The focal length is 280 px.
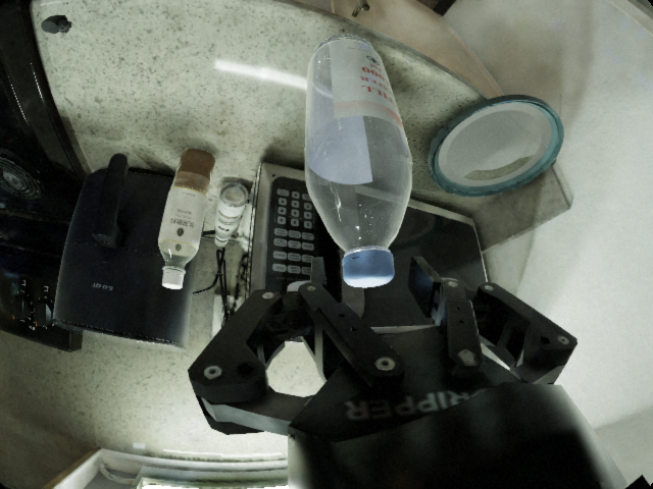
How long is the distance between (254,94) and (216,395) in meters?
0.342

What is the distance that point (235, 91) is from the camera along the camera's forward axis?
0.987 ft

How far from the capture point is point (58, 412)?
359mm

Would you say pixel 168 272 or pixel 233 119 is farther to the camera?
pixel 233 119

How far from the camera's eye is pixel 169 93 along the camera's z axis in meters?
0.285

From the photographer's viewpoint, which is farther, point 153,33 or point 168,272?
point 168,272

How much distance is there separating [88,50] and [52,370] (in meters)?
0.697

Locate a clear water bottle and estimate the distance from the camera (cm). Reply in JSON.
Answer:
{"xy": [339, 86], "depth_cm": 18.9}

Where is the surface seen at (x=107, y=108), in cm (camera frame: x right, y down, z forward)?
(-31.5, -19.6, 28.0)

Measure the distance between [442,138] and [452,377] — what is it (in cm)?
37.2

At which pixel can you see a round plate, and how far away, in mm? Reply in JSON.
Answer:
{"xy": [461, 154], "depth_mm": 417}

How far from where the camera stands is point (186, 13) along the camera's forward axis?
191 mm

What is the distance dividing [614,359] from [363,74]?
548 mm

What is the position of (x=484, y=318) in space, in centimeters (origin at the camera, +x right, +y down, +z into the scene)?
(7.9, 3.7, 12.0)

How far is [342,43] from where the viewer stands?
0.217 metres

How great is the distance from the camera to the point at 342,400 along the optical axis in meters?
0.067

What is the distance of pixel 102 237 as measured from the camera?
1.014ft

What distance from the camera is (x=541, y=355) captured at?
0.241 ft
